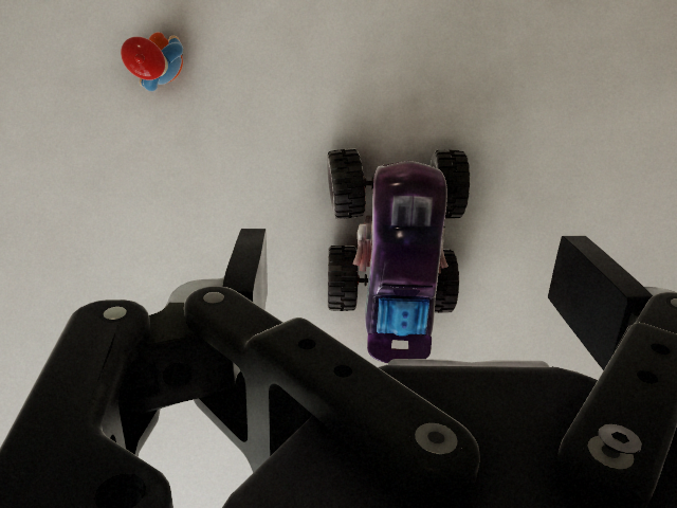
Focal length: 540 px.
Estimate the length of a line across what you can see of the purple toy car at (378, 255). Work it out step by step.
Real size ≈ 5.2 cm
Opposite edges: (327, 255), (455, 255)
Size in pixels = 455 − 327 = 128 px
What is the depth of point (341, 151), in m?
0.206
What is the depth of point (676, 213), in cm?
23.9
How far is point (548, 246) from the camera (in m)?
0.241
